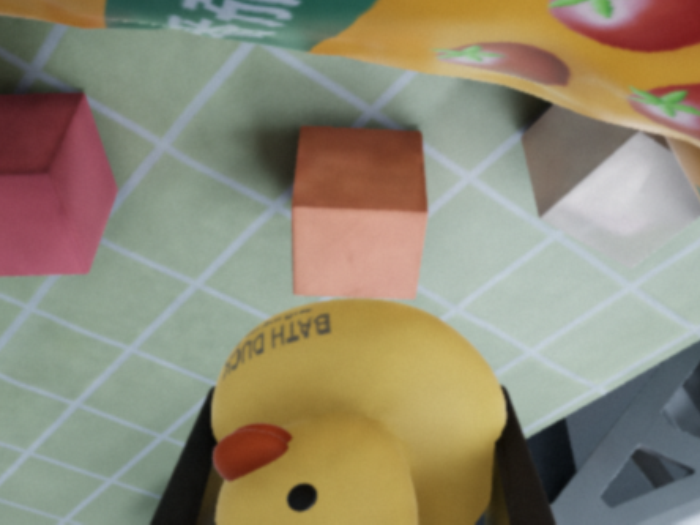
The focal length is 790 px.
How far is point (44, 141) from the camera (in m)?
0.20
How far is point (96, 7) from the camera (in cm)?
10.8
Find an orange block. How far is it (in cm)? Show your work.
Pixel: (338, 175)
Edge pixels: (291, 210), (427, 215)
Size in the image = √((427 − 291)² + (215 − 210)²) = 136 px
Physical size ≈ 3.5 cm
Depth = focal length × physical size ÷ size in the image = 790 × 3.5 ÷ 136 = 20.3 cm
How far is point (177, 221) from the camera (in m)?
0.25
